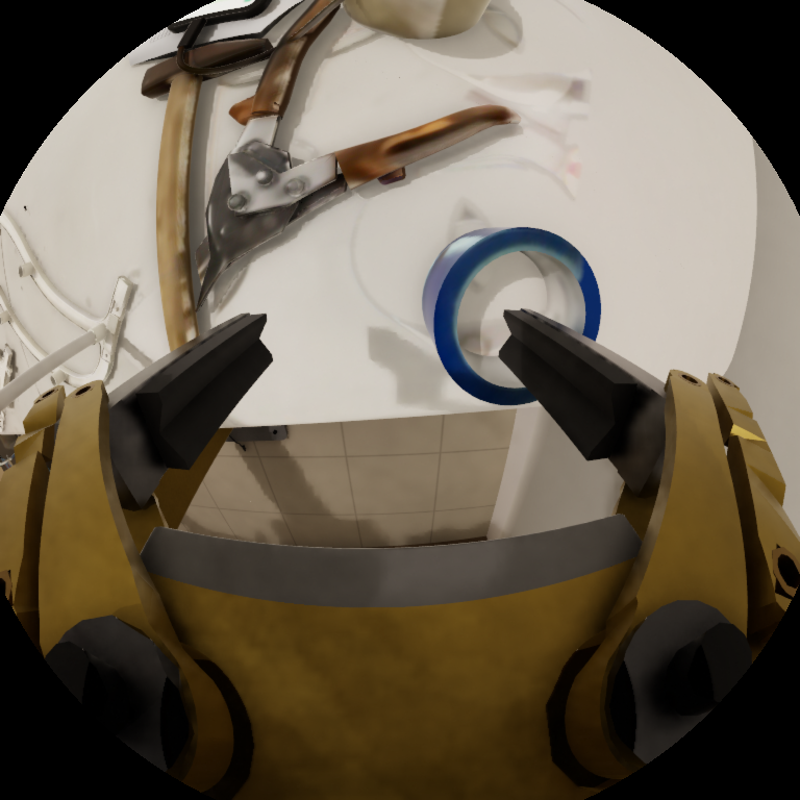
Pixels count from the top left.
[request] What lateral offset do the fingertips have to make up to be aligned with the white pole at pixel column 88, row 340? Report lengths in centimeters.
[reply] 24.1 to the left
[request] What lateral offset do the fingertips have to make up to be aligned with the blue tape roll at pixel column 440, row 305? Report lengths in centimeters.
[reply] 2.7 to the right
[request] What lateral offset do the fingertips have to make up to be aligned with the hammer at pixel column 179, row 319? Report lengths in centimeters.
[reply] 14.0 to the left
[request] What lateral offset do the fingertips have to make up to be aligned with the spot at pixel column 246, row 213? Report lengths in centimeters.
[reply] 8.0 to the left
[request] What lateral offset do the fingertips have to make up to be aligned with the spot at pixel column 172, row 160? Report lengths in centimeters.
[reply] 13.3 to the left
[request] What lateral offset do the fingertips have to make up to be aligned with the spot at pixel column 466, row 241? Report lengths in centimeters.
[reply] 4.4 to the right
[request] Going 2.2 cm along the direction the fingers point: short of the hammer at pixel column 179, row 319 still?
[reply] Yes.
[request] How much reach is still needed along the approach axis to get level with the spot at pixel column 246, row 213? Report lengths in centimeters. Just the number.
[reply] 4.5
